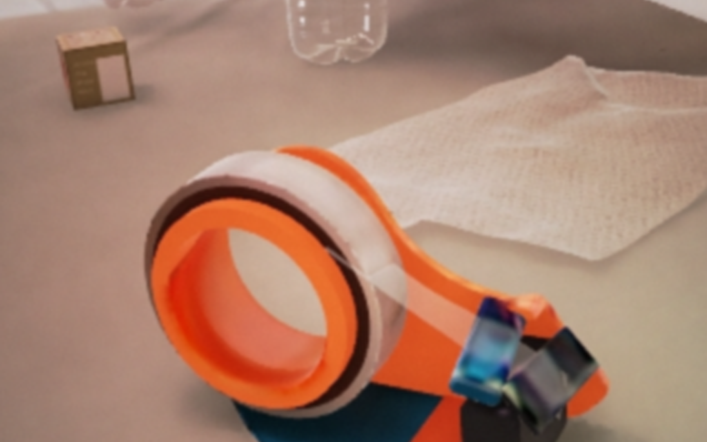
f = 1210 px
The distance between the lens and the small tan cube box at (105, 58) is 81 cm.
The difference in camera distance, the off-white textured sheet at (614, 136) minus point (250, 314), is 21 cm.
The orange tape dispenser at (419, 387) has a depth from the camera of 45 cm.
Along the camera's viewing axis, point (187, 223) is 41 cm out.
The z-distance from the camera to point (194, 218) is 41 cm.
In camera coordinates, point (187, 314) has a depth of 44 cm.
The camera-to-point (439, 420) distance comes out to 43 cm.
